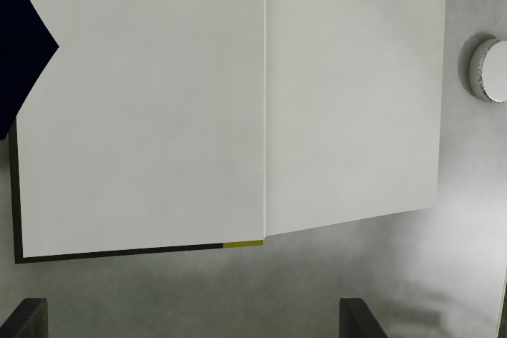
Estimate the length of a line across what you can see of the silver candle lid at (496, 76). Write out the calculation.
True size ≈ 6.3 cm
Endpoints: (496, 38), (496, 103)
Apparent size = 103 - 38 = 65 px
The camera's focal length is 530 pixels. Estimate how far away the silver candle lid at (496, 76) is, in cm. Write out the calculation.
Distance = focal length · true size / apparent size = 530 · 6.3 / 65 = 51.4 cm
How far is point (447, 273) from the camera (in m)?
0.540
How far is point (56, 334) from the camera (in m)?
0.383
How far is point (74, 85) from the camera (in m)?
0.306
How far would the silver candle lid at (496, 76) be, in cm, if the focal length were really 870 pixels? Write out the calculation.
Distance = focal length · true size / apparent size = 870 · 6.3 / 65 = 84.3 cm
